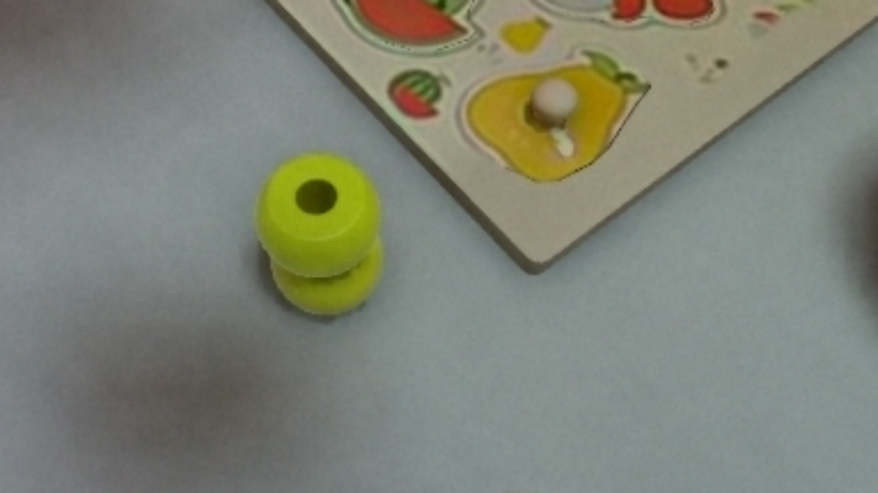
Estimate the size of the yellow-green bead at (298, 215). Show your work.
Real size ≈ 3.1 cm
Opposite edges: (255, 215), (379, 215)
Size in pixels = 379 - 255 = 124 px
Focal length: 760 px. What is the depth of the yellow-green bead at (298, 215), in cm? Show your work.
Depth = focal length * real size / size in pixels = 760 * 3.1 / 124 = 19.0 cm
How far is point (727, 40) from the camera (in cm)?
25.2
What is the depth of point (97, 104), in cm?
25.0
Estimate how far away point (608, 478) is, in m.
0.19
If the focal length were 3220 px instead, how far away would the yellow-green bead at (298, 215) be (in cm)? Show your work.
Depth = focal length * real size / size in pixels = 3220 * 3.1 / 124 = 80.5 cm
